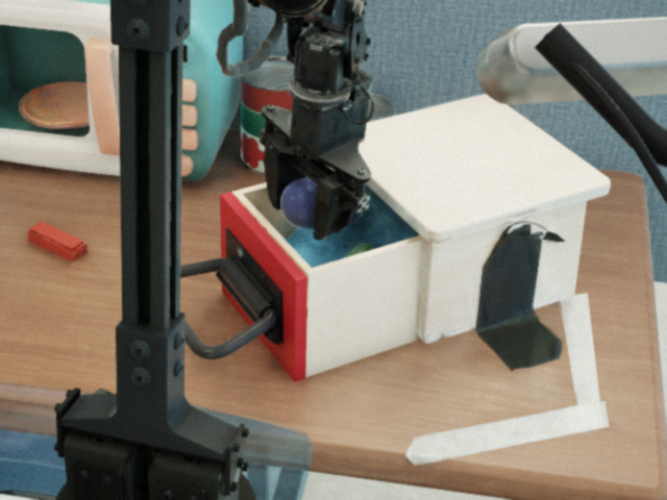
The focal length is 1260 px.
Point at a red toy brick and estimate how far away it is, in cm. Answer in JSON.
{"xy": [53, 243], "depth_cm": 95.7}
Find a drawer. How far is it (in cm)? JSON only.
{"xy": [332, 326], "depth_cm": 84.0}
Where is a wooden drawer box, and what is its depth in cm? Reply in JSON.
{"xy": [530, 219], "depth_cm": 87.1}
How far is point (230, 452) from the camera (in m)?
0.567
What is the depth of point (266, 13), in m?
1.077
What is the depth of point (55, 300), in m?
0.914
